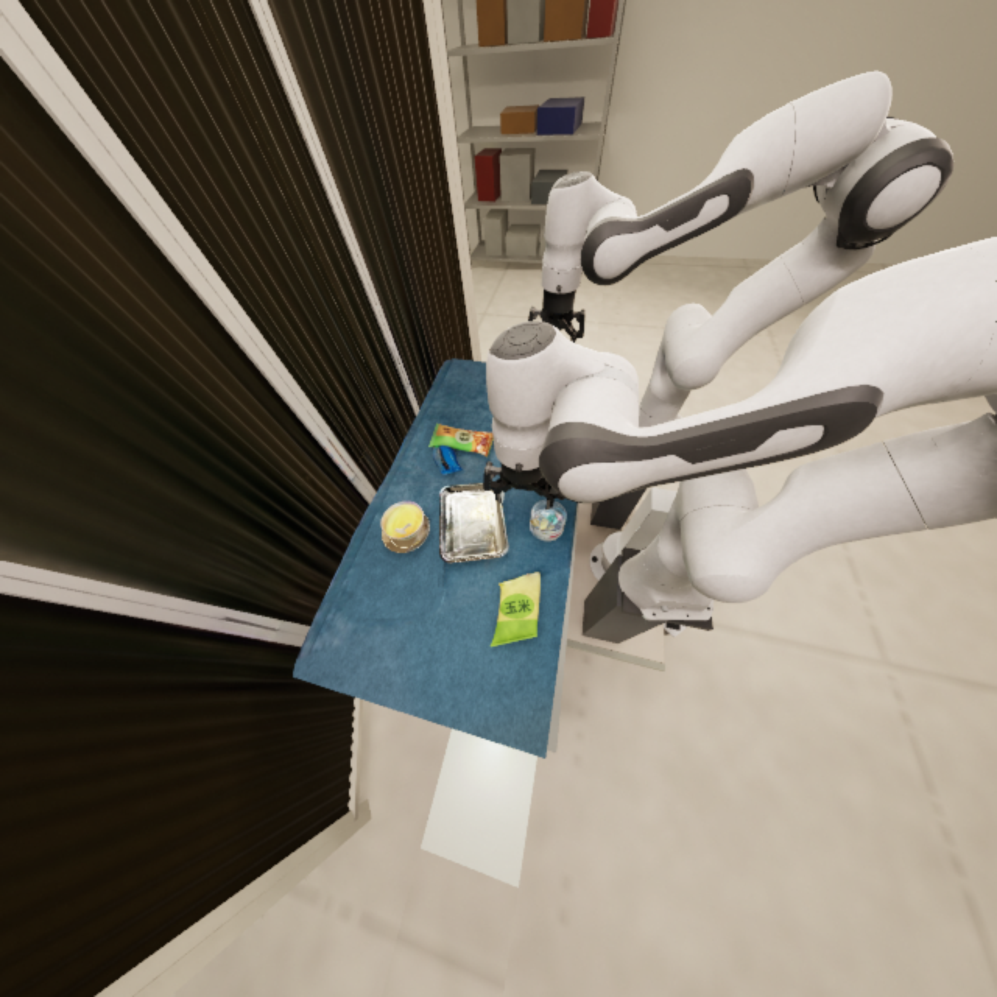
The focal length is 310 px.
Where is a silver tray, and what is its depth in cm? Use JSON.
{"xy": [465, 519], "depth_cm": 93.4}
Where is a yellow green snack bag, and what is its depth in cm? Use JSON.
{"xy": [513, 606], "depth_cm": 76.2}
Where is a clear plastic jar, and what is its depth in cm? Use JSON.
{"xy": [539, 521], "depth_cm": 84.2}
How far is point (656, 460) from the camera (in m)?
0.272
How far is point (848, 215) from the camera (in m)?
0.474
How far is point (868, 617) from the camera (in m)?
1.376
